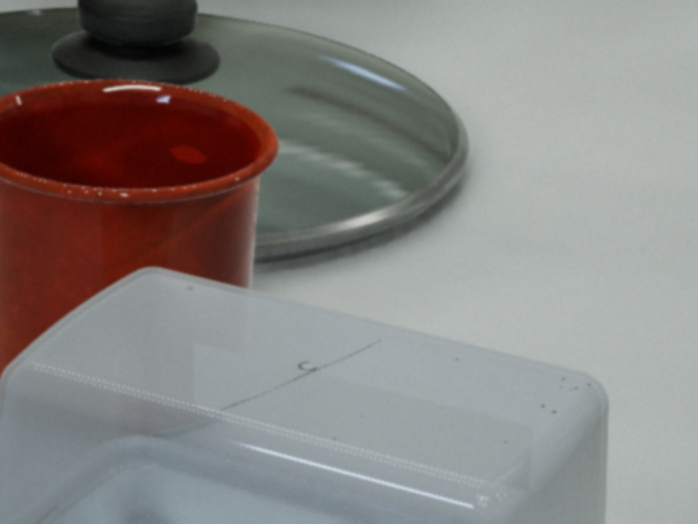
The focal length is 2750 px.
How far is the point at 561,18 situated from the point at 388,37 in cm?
8.4

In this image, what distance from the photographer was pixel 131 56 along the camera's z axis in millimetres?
989

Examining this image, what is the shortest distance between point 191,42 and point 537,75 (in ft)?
0.559

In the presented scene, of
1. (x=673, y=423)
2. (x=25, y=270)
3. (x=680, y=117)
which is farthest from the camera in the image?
(x=680, y=117)

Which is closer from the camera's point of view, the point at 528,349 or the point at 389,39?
the point at 528,349

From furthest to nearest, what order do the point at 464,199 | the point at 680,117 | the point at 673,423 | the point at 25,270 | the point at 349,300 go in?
1. the point at 680,117
2. the point at 464,199
3. the point at 349,300
4. the point at 673,423
5. the point at 25,270

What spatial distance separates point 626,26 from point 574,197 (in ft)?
0.655

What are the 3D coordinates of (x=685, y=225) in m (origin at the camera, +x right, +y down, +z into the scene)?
(0.120, -0.013, 0.982)

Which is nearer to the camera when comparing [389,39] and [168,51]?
[168,51]

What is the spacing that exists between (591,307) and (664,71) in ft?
0.796

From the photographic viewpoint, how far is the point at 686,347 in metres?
0.889

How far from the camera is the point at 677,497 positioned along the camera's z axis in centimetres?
79.6

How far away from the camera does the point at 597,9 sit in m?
1.199

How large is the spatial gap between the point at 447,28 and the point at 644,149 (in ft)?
0.482

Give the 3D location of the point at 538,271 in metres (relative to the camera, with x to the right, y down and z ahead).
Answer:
(0.065, 0.003, 0.937)

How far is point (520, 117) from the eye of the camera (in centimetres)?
107.2

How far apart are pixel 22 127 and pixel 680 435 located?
0.719ft

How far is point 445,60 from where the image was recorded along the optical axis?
44.32 inches

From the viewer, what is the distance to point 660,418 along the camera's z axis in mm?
841

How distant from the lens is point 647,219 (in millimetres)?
985

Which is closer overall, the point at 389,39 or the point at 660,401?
the point at 660,401

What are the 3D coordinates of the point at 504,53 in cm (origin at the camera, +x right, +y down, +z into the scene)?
(6.5, -8.6, 113.9)

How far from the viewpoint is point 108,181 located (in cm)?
85.3
